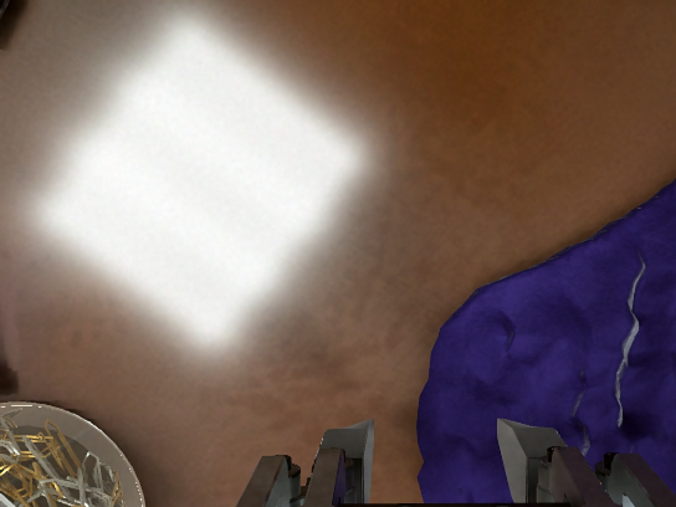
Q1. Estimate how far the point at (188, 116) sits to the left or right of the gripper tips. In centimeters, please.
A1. left 8.8

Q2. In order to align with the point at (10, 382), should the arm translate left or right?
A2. left

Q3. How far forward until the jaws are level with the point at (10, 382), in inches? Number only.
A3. 0.7

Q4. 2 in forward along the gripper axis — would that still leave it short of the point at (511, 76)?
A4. no

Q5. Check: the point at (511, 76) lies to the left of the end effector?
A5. no

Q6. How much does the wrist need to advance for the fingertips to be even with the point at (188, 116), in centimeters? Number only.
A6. 1.9

